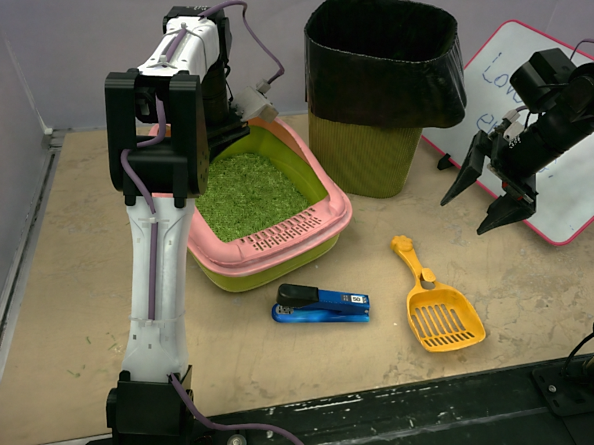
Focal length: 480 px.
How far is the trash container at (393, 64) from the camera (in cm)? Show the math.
Actual size ~ 25.9 cm
Edge pixels: (304, 64), (463, 64)
Size in the image = 463 - 304 = 159 px
Depth = focal length * actual size / size in the image = 480 * 25.9 / 159 = 78.2 cm
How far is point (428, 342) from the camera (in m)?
0.718
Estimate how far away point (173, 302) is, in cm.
50.6
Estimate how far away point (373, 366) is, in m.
0.704
